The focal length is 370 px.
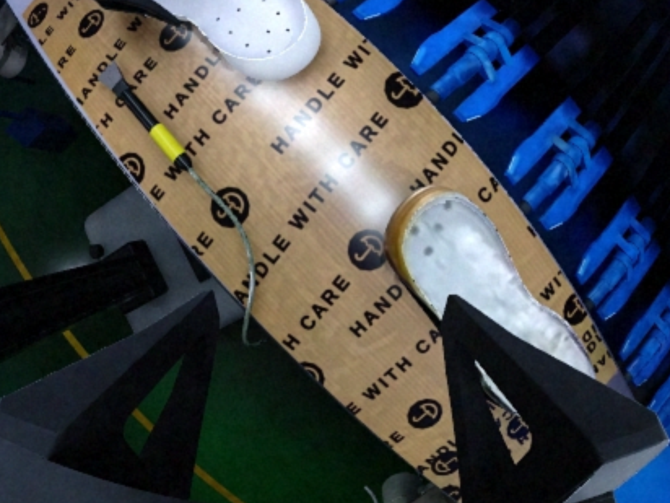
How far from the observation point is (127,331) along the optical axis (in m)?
1.15

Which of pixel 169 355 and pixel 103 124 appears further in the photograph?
pixel 103 124

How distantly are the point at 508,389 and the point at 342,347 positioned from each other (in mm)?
245

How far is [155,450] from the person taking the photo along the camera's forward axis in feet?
0.28

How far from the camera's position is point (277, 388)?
1177 millimetres

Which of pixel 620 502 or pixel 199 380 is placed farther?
pixel 620 502

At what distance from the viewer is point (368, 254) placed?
0.30m

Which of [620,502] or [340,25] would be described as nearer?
[340,25]

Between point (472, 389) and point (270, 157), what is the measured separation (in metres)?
0.24

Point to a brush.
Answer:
(134, 103)

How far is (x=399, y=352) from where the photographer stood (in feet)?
1.02

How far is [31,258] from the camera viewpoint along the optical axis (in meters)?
1.12

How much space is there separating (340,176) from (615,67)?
0.38 metres

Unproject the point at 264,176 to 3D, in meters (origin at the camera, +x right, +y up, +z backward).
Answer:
(-0.057, 0.060, -0.292)

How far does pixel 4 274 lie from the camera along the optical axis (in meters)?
1.13

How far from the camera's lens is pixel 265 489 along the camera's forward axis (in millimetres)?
1232

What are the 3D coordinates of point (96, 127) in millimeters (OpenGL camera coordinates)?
(-223, 115, -285)

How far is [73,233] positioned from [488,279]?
1357mm
